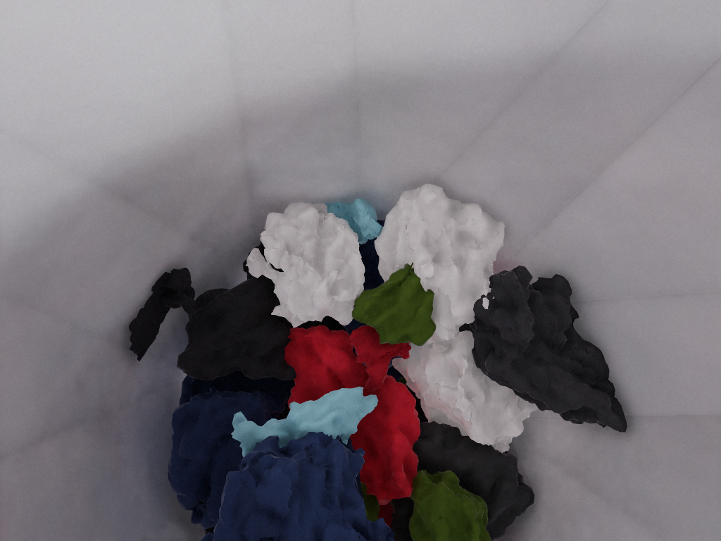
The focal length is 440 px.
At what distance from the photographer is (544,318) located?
0.512 feet

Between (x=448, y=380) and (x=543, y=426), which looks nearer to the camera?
(x=448, y=380)

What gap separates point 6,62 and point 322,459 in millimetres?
113

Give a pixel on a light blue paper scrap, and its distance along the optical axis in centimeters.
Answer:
(330, 411), 13.6 centimeters

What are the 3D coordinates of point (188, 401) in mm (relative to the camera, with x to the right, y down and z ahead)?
(-75, 57, 193)

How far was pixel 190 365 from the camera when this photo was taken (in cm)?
17.1

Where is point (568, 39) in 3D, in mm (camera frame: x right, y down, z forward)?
(46, -51, 98)

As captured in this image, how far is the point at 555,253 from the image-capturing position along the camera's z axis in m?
0.157

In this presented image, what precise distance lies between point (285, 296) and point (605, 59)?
0.121m

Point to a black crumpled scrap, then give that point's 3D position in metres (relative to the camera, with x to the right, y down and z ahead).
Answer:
(518, 346), at (0.053, 0.025, 0.150)

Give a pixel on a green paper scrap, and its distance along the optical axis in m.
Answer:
(396,320), 0.155 m

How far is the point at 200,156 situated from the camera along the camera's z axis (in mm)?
127

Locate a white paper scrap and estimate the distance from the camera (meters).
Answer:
[308, 258], 0.166 meters

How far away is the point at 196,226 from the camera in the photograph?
158 mm

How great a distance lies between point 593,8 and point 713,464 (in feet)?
0.390

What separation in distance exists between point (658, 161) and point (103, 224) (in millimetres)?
142

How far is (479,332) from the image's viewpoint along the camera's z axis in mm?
159

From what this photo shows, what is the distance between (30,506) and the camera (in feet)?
0.375

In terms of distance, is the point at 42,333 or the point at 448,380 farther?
the point at 448,380

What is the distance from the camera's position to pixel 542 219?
5.98 inches

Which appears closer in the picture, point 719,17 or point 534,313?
point 719,17
